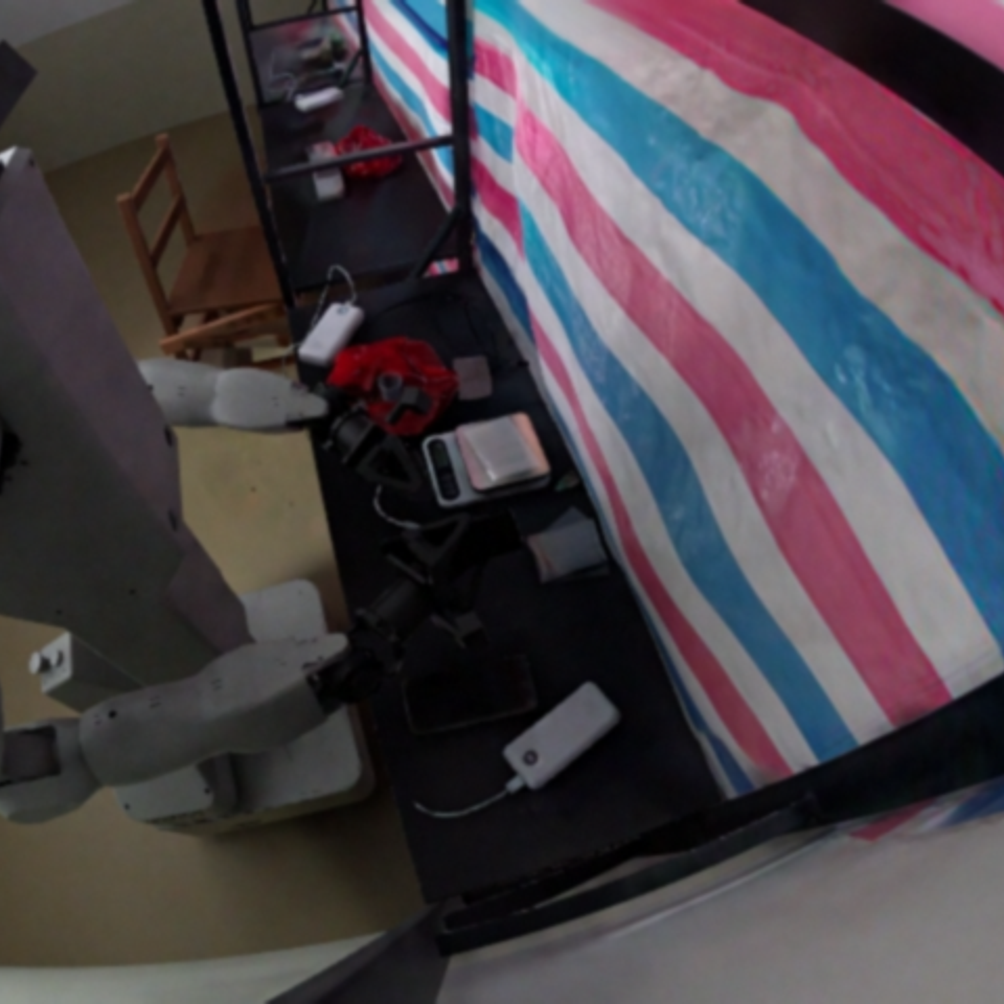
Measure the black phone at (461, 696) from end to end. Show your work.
Actual size ≈ 17.1 cm
Edges: (406, 709), (533, 681)
Size in pixels = √((533 − 406)² + (709 − 681)²) = 130 px
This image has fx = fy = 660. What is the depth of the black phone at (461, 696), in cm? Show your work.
Depth = focal length × actual size ÷ size in pixels = 660 × 17.1 ÷ 130 = 86.8 cm
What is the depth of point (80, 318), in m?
0.503
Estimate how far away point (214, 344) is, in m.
1.707
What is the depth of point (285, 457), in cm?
196.6
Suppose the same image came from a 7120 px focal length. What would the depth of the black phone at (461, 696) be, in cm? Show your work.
Depth = focal length × actual size ÷ size in pixels = 7120 × 17.1 ÷ 130 = 936.6 cm
